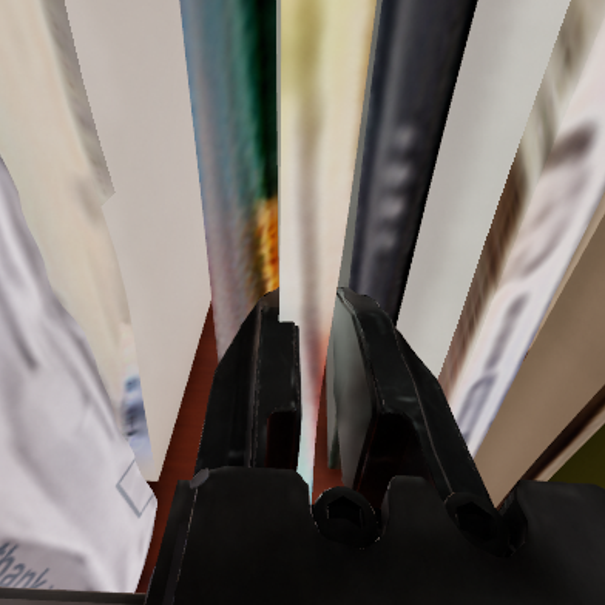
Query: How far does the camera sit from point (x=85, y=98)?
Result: roughly 3.5 inches
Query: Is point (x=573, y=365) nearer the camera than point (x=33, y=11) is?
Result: no
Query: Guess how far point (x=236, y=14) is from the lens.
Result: roughly 2.7 inches
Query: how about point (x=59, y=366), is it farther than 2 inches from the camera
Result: yes
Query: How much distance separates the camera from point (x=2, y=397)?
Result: roughly 3.5 inches
